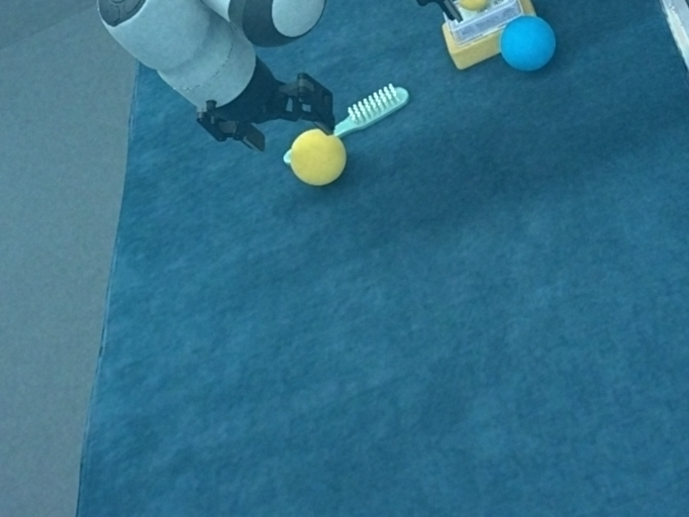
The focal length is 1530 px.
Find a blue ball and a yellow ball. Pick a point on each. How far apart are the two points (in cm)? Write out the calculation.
Blue ball: at (528, 53), depth ≈ 173.0 cm
Yellow ball: at (327, 154), depth ≈ 173.6 cm
Gap in the image plane ≈ 25.5 cm
Depth gap = 173.6 − 173.0 = 0.6 cm
Distance = √(gap in the image plane² + depth gap²) = √(25.5² + 0.6²) = 25.5 cm
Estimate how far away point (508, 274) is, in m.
1.538
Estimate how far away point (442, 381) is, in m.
1.468
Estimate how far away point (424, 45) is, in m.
1.904
